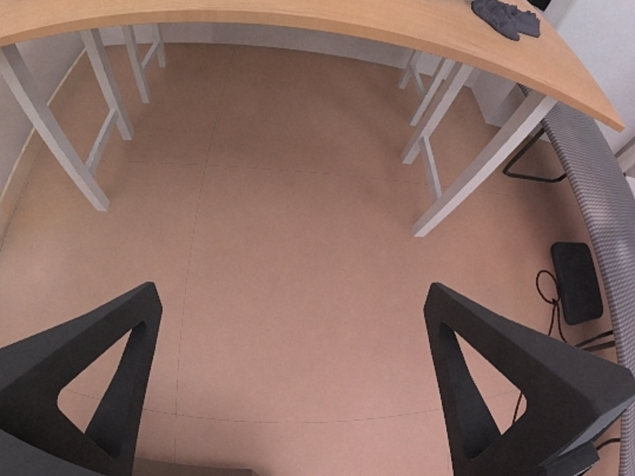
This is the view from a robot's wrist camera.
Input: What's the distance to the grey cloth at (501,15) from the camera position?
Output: 34.4 centimetres
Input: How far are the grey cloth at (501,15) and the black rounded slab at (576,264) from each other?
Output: 127.6 centimetres
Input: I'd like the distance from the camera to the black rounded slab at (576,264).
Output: 112.3 centimetres
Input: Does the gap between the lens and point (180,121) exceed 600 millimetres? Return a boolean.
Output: true
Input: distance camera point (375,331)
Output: 91.5 centimetres
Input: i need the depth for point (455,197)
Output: 82.5 centimetres
